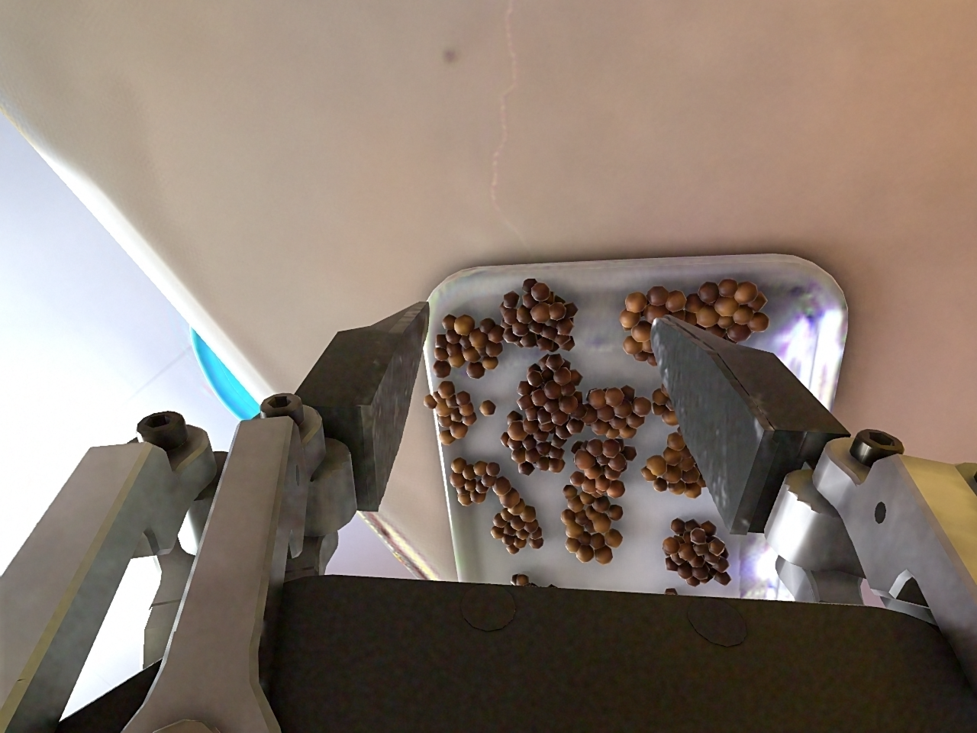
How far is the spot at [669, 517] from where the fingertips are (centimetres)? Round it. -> The spot at [669, 517] sits 13 cm from the gripper's fingertips.
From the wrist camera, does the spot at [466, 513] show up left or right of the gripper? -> In the photo, the spot at [466, 513] is found to the left of the gripper.
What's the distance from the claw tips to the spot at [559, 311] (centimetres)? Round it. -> From the end effector fingertips to the spot at [559, 311] it is 4 cm.
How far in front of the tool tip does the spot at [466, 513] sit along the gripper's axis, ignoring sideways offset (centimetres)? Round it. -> Moving straight along its axis, the tool tip reaches the level of the spot at [466, 513] after 5 cm.
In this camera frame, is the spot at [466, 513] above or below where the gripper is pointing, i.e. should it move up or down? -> Per the wrist feed, pointing the jaws at the spot at [466, 513] needs a move down.
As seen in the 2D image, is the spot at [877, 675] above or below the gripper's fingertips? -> The spot at [877, 675] appears below the gripper's fingertips in the 2D image.
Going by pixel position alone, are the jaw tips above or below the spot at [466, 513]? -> The jaw tips appear above the spot at [466, 513] in the photo.
